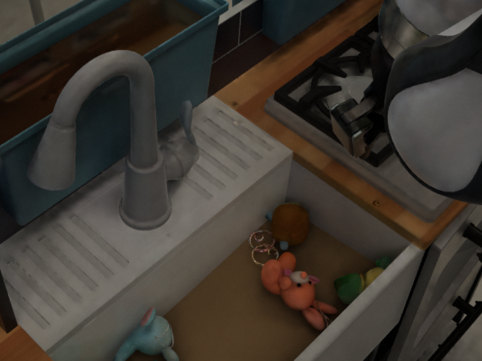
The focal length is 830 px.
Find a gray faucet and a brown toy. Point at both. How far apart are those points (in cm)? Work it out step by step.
Gray faucet: pixel (140, 195), depth ≈ 75.4 cm
Brown toy: pixel (288, 225), depth ≈ 86.9 cm
Offset across the image ≈ 15.2 cm
Depth offset = 86.9 - 75.4 = 11.5 cm
Total distance = √(offset across the image² + depth offset²) = √(15.2² + 11.5²) = 19.1 cm
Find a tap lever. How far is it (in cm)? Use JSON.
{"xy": [184, 110], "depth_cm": 75.2}
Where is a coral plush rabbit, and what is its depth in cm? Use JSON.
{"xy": [274, 277], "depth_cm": 81.9}
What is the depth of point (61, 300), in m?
0.73
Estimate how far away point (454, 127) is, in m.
0.42
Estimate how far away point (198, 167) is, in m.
0.84
